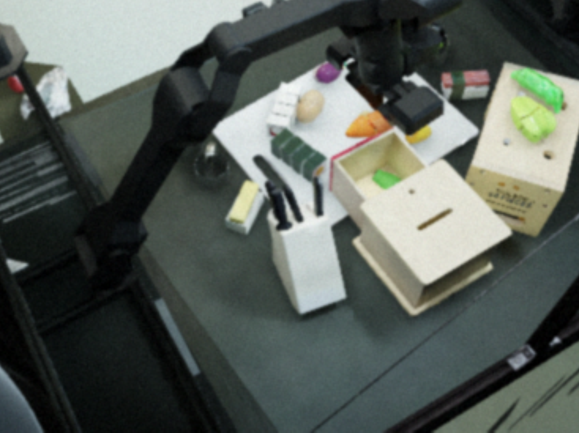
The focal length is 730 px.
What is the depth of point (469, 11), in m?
1.371
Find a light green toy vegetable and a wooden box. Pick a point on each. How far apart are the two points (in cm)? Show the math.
Light green toy vegetable: at (538, 129), depth: about 102.7 cm
Wooden box: at (433, 252), depth: about 99.5 cm
Difference across the image: about 23.2 cm
Depth difference = 102.7 - 99.5 = 3.2 cm
Distance = sqrt(difference across the image^2 + depth difference^2) = sqrt(23.2^2 + 3.2^2) = 23.4 cm
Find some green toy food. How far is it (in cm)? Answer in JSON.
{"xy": [527, 106], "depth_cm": 104.4}
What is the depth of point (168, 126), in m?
0.870
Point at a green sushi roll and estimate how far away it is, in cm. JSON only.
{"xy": [287, 156], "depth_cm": 118.7}
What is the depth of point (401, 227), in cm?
101.9
